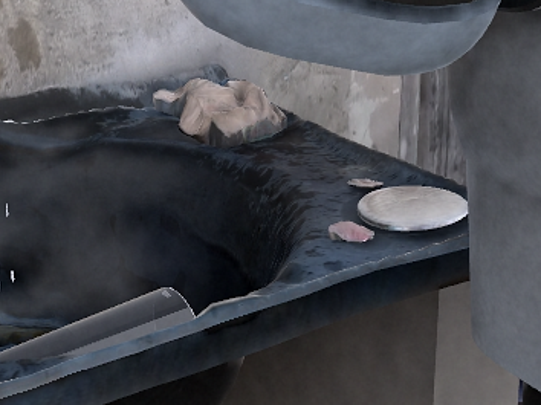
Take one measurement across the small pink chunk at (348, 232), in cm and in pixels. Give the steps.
Actual size: about 3.7 cm
Endpoints: (328, 232), (372, 232)
Size in pixels = 372 - 328 = 44 px
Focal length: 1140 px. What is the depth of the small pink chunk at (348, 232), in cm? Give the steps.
Depth = focal length * actual size / size in pixels = 1140 * 3.7 / 44 = 95.9 cm
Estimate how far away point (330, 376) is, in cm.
109.5
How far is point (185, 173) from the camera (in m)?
1.174
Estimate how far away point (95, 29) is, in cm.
126.4
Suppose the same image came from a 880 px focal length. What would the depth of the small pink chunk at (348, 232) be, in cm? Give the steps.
Depth = focal length * actual size / size in pixels = 880 * 3.7 / 44 = 74.0 cm
